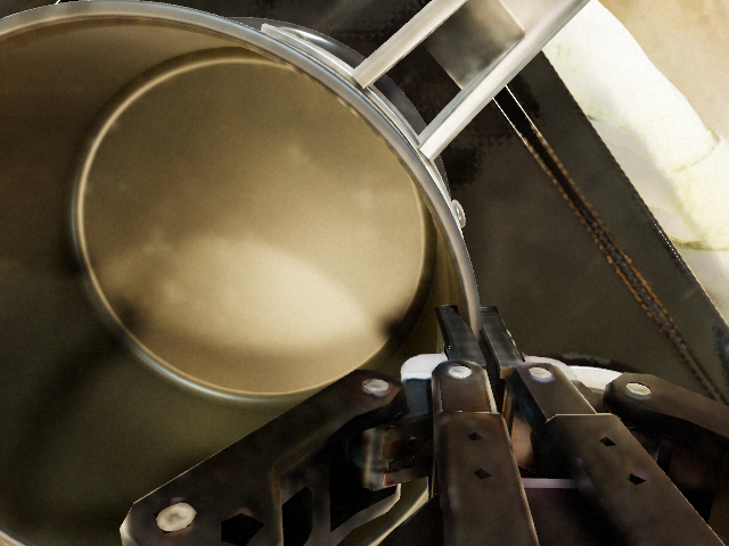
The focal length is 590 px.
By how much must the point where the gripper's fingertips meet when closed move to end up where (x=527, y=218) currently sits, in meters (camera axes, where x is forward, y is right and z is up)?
(0.109, 0.049, 0.045)

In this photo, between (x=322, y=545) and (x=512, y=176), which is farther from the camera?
(x=512, y=176)

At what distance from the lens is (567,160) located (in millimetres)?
265

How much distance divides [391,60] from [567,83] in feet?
0.728

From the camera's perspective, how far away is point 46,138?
0.218m

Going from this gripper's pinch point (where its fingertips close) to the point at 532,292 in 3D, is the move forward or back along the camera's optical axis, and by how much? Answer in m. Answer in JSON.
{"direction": "forward", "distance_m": 0.122}

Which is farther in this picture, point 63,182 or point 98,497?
point 63,182

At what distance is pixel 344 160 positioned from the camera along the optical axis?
0.811ft

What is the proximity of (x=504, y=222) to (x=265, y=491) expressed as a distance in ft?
0.709

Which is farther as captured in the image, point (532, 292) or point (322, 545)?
point (532, 292)

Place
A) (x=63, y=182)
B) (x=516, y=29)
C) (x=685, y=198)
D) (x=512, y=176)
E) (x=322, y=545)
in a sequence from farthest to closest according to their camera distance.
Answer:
(x=685, y=198) → (x=512, y=176) → (x=63, y=182) → (x=516, y=29) → (x=322, y=545)

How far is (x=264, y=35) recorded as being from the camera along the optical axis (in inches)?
5.16

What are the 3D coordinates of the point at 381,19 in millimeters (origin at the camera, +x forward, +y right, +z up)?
(251, 7, 108)

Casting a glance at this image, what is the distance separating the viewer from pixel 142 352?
28.2 cm

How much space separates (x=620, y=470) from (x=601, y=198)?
20.6 centimetres

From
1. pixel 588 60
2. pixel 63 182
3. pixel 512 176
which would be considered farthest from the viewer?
pixel 588 60

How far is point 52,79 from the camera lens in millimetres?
183

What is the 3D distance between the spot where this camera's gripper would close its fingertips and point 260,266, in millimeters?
122

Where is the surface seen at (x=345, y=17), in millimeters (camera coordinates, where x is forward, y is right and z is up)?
(250, -8, 109)

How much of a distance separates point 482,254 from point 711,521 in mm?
185

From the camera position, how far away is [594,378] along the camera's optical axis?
11.73 inches

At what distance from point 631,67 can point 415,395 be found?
0.871 ft

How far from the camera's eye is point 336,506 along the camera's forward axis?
11.8cm

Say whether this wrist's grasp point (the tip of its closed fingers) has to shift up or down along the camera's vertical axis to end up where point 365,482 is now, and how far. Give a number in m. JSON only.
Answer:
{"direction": "down", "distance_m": 0.024}

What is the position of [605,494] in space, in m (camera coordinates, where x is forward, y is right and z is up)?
(0.085, 0.035, -0.032)

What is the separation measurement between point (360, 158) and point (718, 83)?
115.4cm

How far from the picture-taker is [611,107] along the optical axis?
1.086 ft
